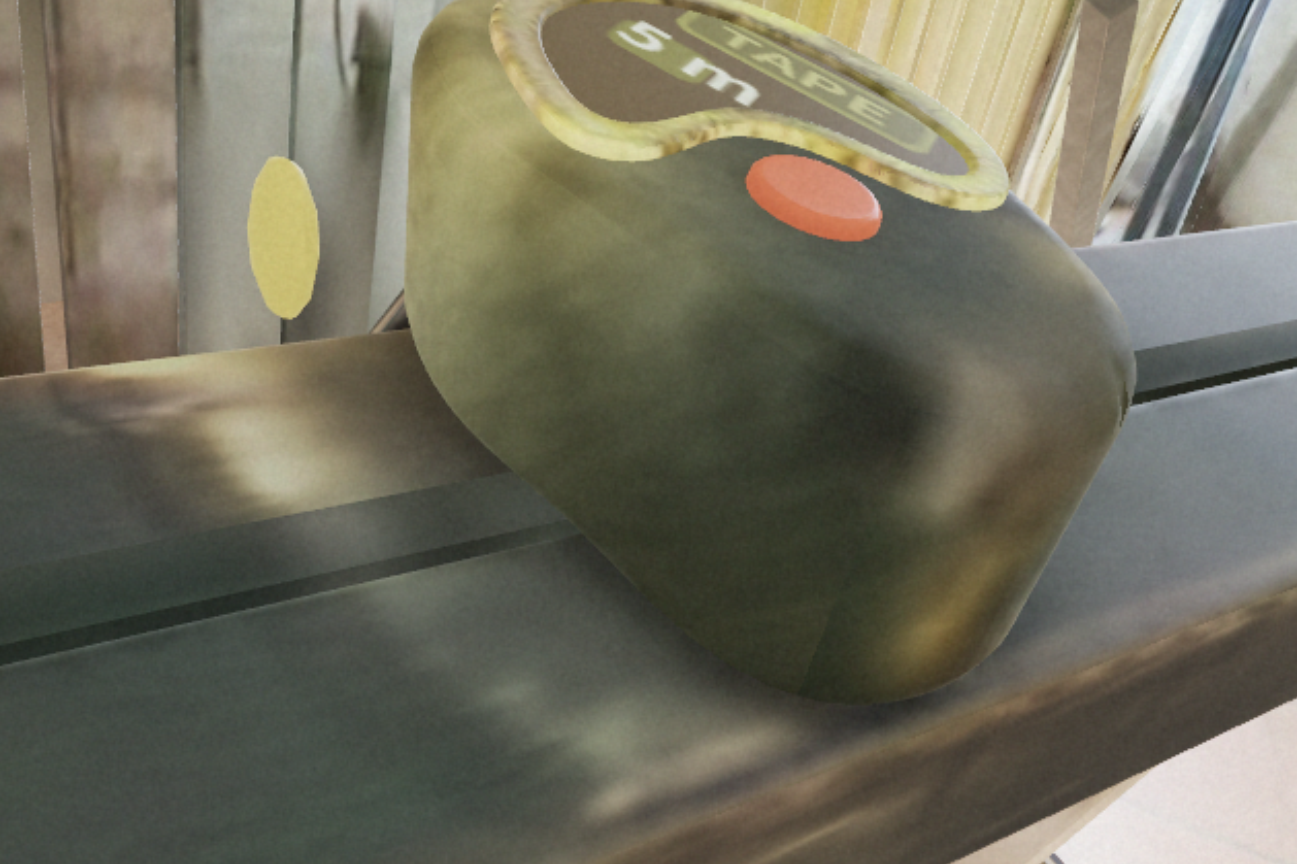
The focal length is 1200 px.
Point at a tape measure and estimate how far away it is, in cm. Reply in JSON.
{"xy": [865, 363], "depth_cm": 7.8}
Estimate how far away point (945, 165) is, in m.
0.103
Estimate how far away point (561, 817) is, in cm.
8.5
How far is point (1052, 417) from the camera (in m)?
0.080
